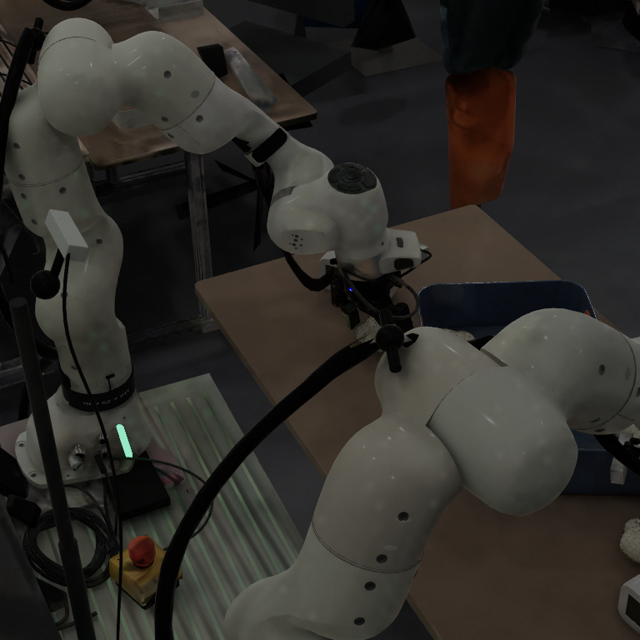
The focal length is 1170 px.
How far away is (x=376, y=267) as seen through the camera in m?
1.796

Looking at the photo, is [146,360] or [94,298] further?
[146,360]

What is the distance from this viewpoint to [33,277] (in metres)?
1.249

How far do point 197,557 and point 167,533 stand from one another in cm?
7.0

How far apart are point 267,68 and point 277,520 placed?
1.733 m

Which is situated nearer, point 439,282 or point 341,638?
point 341,638

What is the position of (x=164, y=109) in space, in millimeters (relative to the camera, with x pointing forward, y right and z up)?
(1595, -211, 286)

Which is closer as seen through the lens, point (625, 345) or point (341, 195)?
point (625, 345)

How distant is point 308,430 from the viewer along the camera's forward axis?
1813 mm

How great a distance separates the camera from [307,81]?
142.00 inches

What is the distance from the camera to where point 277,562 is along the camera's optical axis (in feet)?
5.870

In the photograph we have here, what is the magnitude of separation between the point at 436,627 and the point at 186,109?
763mm

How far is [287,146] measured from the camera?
5.870ft

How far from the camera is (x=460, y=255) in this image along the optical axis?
219.2 cm

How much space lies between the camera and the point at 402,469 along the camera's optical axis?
3.407 ft

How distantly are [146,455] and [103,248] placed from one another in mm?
381

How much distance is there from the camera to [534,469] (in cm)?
101.7

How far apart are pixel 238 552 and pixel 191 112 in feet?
2.215

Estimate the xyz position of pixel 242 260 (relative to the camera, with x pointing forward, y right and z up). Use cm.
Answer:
(379.2, -25.2, 19.2)

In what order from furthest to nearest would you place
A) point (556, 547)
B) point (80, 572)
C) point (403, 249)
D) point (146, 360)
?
point (146, 360) > point (403, 249) > point (556, 547) > point (80, 572)

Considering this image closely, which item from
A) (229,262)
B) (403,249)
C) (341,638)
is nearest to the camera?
(341,638)

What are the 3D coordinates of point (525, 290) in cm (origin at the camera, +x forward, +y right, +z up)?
(196.2, 34.3, 4.9)

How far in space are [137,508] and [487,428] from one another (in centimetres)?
95.2
